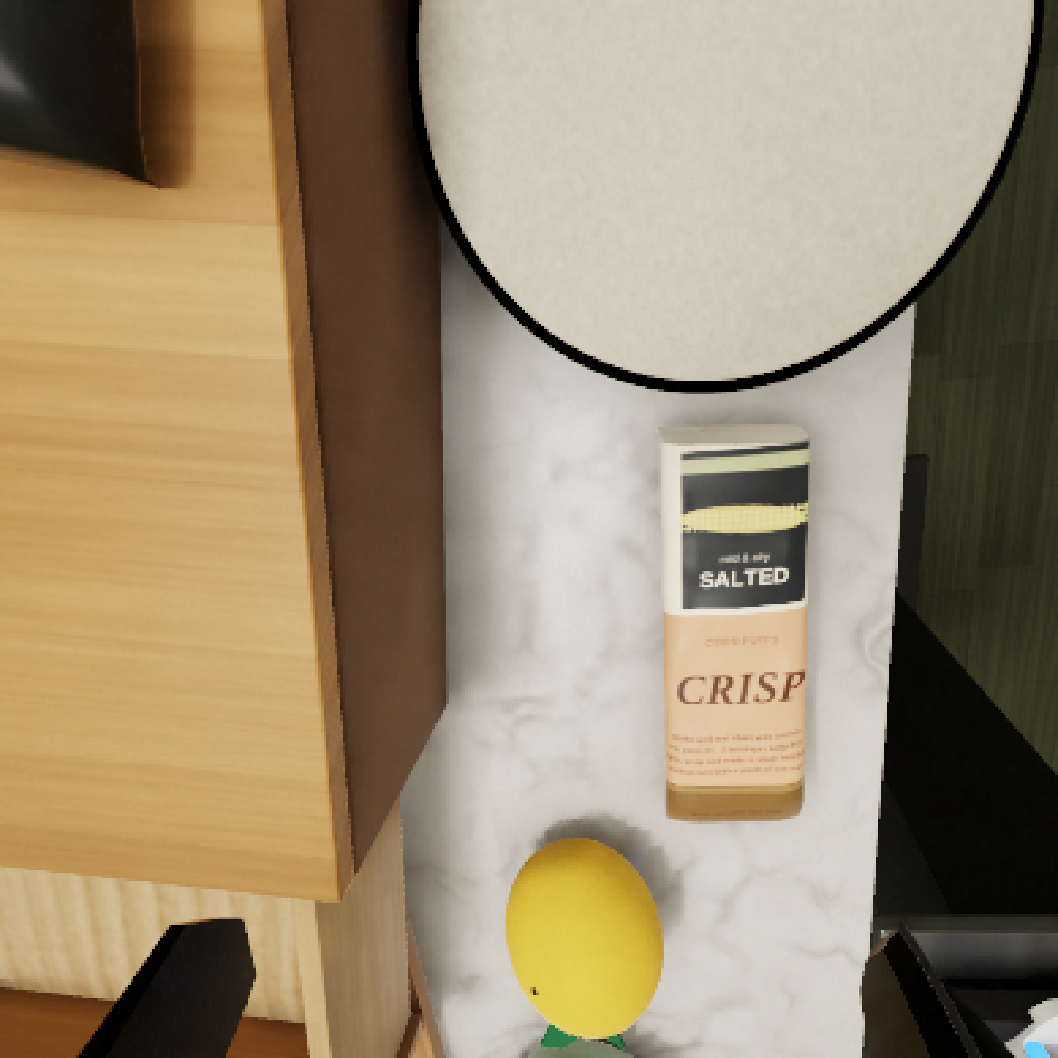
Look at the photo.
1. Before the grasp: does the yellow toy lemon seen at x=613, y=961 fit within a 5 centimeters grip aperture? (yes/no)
No
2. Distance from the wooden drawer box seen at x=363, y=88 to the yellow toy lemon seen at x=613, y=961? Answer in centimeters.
35.5 centimeters
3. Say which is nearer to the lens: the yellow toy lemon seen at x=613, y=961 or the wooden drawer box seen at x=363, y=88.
The wooden drawer box
